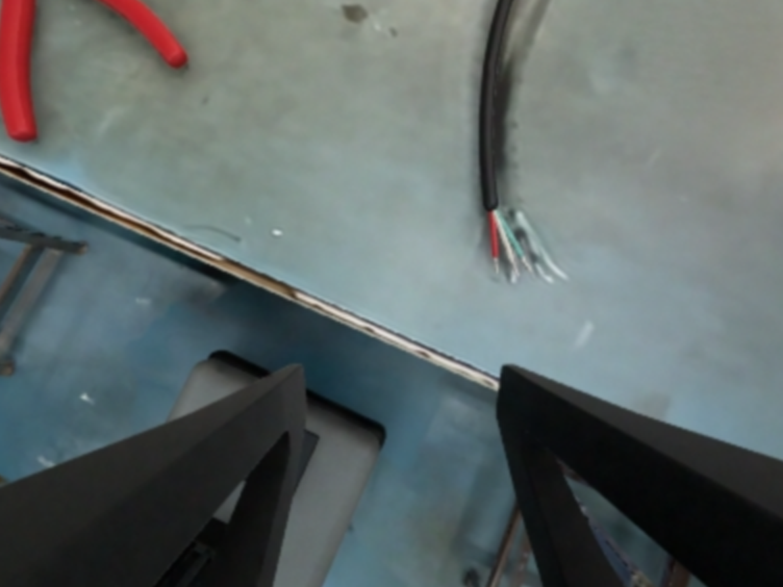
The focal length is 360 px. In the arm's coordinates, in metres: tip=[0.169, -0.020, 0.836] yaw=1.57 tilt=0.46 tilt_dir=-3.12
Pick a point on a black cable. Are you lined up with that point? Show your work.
Black cable: at (489, 120)
Going straight down, the gripper lands at: (389, 326)
Offset right in the picture ≈ 0.049 m
Offset up in the picture ≈ 0.116 m
Picture right, in the arm's axes = (cos(yaw), sin(yaw)) = (cos(1.57), sin(1.57)) = (0.001, 1.000)
Picture up, in the arm's axes = (-sin(yaw), cos(yaw)) = (-1.000, 0.001)
Move = offset right × picture right + offset up × picture up = 0.049 × (0.001, 1.000) + 0.116 × (-1.000, 0.001) = (-0.116, 0.049) m
New position = tip + move = (0.169, -0.020) + (-0.116, 0.049) = (0.053, 0.029) m
Length of the move = √((-0.116)² + 0.049²) = 0.126 m
Lined up (within 0.02 m)? 0.126 ≥ 0.02, so no
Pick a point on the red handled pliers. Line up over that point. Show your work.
Red handled pliers: at (10, 81)
Going straight down, the gripper lands at: (389, 326)
Offset right in the picture ≈ -0.195 m
Offset up in the picture ≈ 0.138 m
Picture right, in the arm's axes = (cos(yaw), sin(yaw)) = (cos(1.57), sin(1.57)) = (0.001, 1.000)
Picture up, in the arm's axes = (-sin(yaw), cos(yaw)) = (-1.000, 0.001)
Move = offset right × picture right + offset up × picture up = -0.195 × (0.001, 1.000) + 0.138 × (-1.000, 0.001) = (-0.138, -0.195) m
New position = tip + move = (0.169, -0.020) + (-0.138, -0.195) = (0.031, -0.215) m
Length of the move = √((-0.138)² + (-0.195)²) = 0.239 m
Lined up before moving (within 0.02 m)? 0.239 ≥ 0.02, so no
